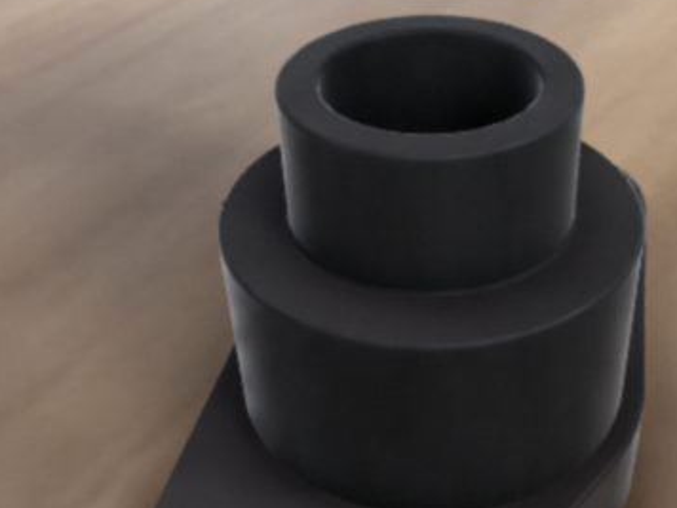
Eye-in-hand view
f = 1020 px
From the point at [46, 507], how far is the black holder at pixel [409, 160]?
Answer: Around 67mm
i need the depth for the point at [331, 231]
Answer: Around 94mm
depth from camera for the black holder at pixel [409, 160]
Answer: Around 86mm
